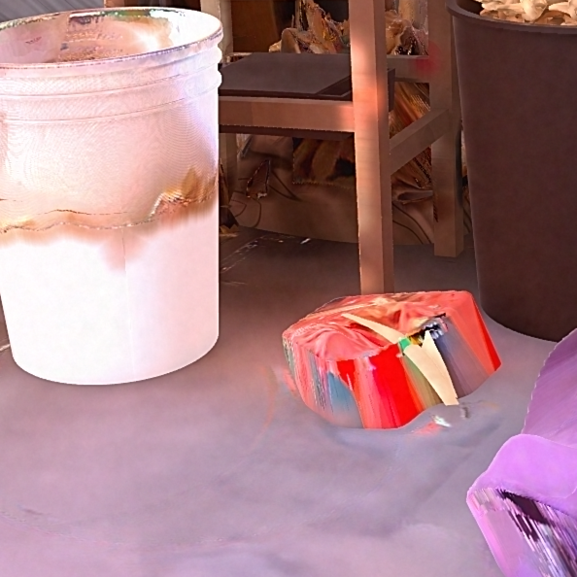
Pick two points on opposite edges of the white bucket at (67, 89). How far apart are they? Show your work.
True span ≈ 45.1 cm
Edge pixels: (81, 9), (119, 383)
Span in pixels = √((119 - 81)² + (383 - 9)²) = 376 px
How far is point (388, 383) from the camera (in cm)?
136.9
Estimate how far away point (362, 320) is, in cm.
143.5
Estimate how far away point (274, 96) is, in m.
1.62
